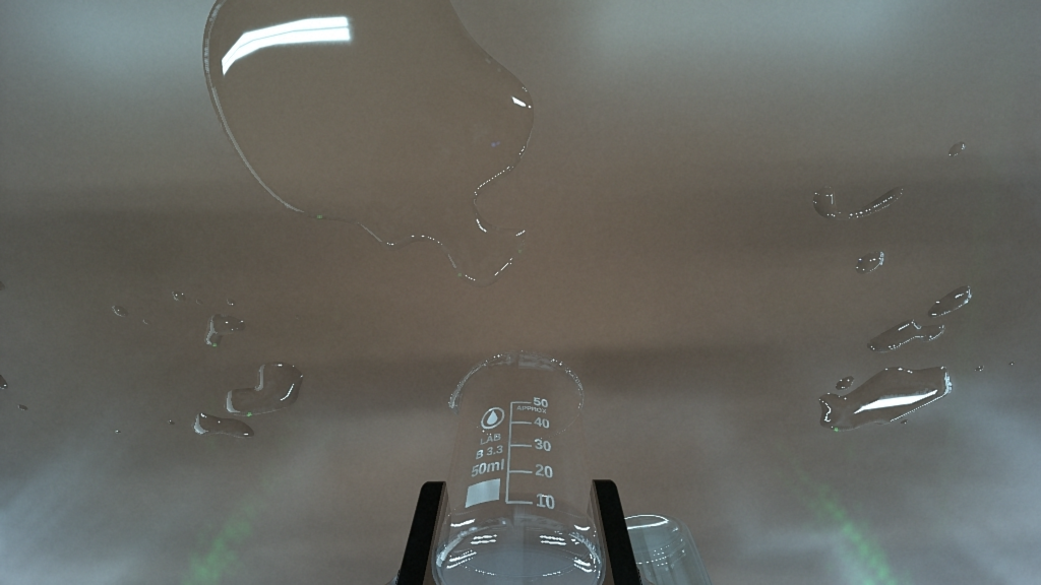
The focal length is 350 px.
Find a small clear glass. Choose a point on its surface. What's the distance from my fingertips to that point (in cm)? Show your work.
Where the fingertips would meet: pixel (518, 493), depth ≈ 10.6 cm
Small clear glass: pixel (484, 527), depth ≈ 7.6 cm
Ahead = object depth - fingertip depth = 7.6 - 10.6 = -3.0 cm
Right of the fingertips ≈ -0.7 cm
Down from the fingertips ≈ -0.9 cm
Distance = √(ahead² + right² + down²) = √((-3.0)² + (-0.7)² + (-0.9)²) = 3.2 cm
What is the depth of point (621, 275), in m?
0.140
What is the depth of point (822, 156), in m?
0.117
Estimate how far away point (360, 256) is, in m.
0.132
